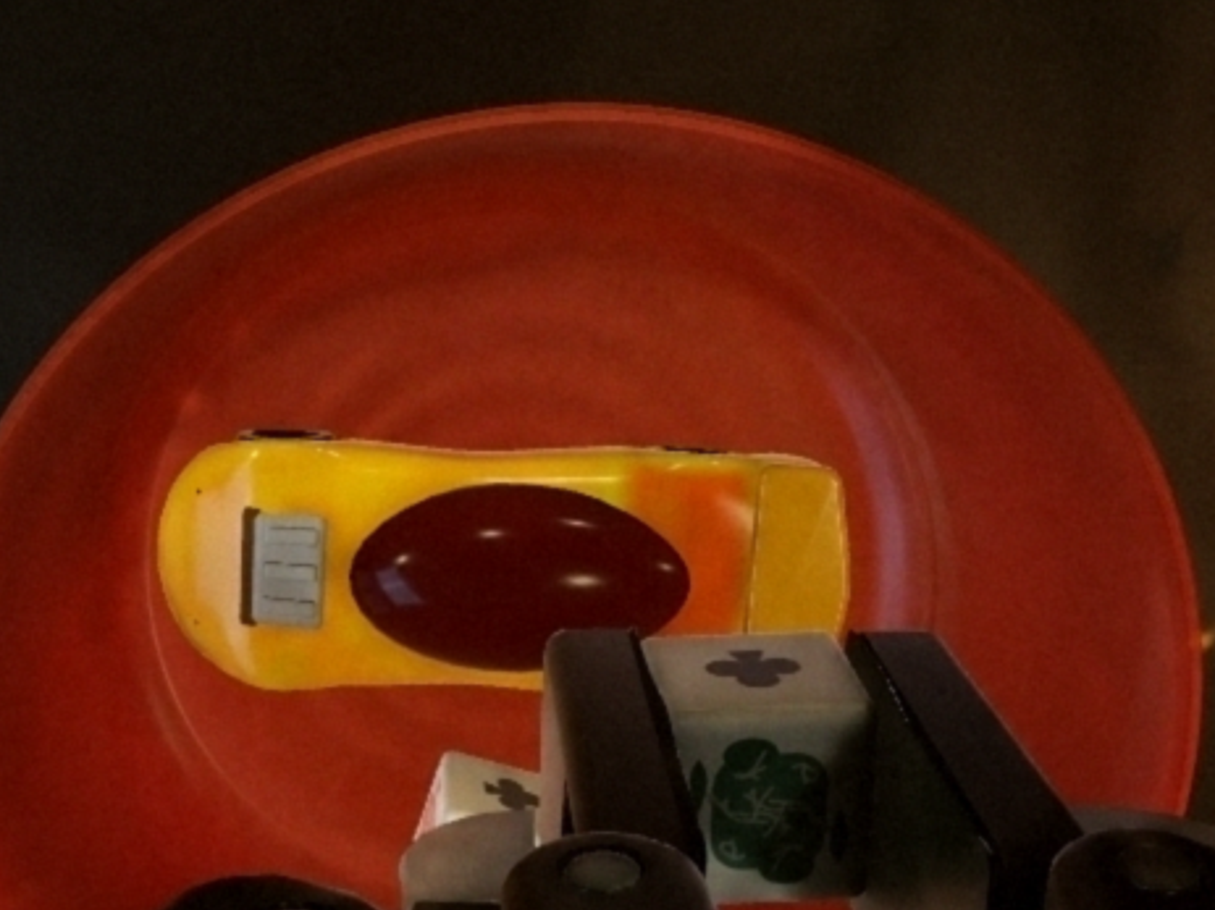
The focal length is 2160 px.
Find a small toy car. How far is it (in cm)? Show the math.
Pixel: (646, 554)
Endpoints: (158, 559), (850, 559)
Span in the image = 850 − 158 = 692 px
Physical span ≈ 7.4 cm
Distance from the camera = focal length × physical span / span in the image = 2160 × 7.4 / 692 = 23.1 cm
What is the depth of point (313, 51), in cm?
22.7
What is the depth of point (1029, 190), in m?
0.233
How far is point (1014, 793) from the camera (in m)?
0.141
